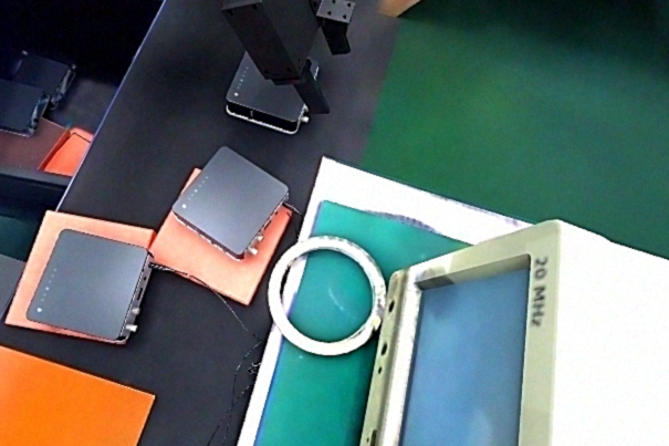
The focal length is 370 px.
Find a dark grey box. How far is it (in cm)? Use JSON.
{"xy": [70, 281], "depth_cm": 42.1}
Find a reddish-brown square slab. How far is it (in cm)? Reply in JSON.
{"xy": [1, 149], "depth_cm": 82.8}
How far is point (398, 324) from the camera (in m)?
0.244
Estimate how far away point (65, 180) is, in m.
0.608
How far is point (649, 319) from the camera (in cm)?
14.5
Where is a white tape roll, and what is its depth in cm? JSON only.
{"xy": [376, 297], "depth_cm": 30.0}
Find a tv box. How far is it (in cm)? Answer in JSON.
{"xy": [2, 106], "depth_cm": 82.2}
